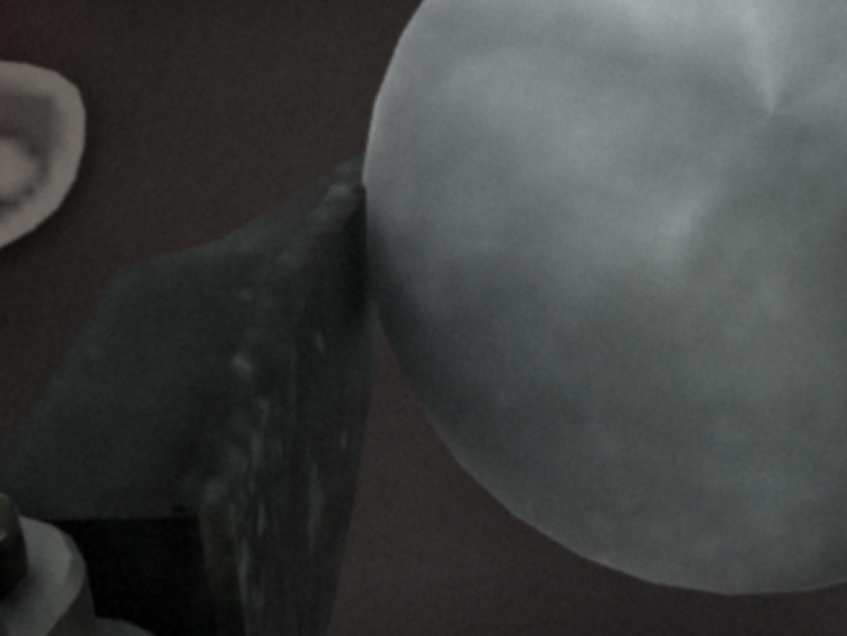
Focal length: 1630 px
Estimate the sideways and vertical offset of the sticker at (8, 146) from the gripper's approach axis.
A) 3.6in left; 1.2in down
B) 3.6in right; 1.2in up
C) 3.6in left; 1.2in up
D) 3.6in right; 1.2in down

A

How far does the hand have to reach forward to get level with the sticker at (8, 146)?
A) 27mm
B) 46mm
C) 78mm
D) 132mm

C

